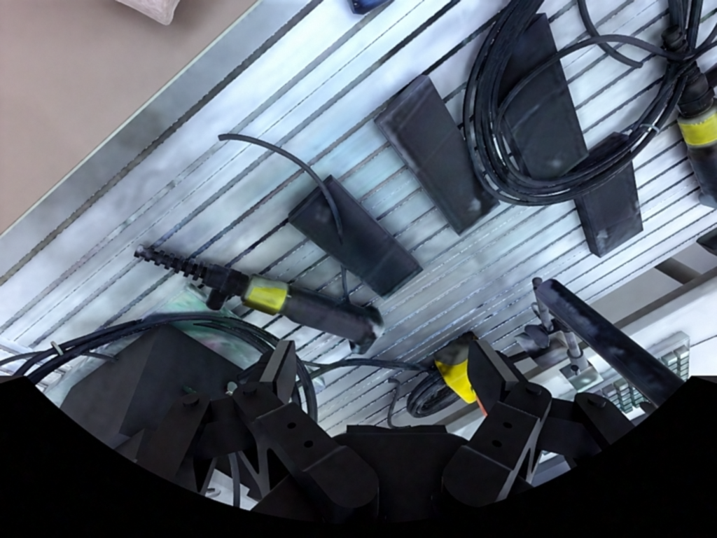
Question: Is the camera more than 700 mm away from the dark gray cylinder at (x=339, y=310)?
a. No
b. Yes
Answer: a

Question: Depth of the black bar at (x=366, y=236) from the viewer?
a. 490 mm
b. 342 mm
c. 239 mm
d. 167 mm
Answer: b

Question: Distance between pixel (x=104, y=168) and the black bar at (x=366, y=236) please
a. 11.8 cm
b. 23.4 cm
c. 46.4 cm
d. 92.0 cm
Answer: b

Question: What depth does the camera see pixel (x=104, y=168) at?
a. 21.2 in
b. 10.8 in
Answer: b

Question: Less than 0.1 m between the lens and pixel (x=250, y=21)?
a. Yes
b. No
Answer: b

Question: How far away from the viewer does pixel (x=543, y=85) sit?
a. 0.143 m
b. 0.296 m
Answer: b

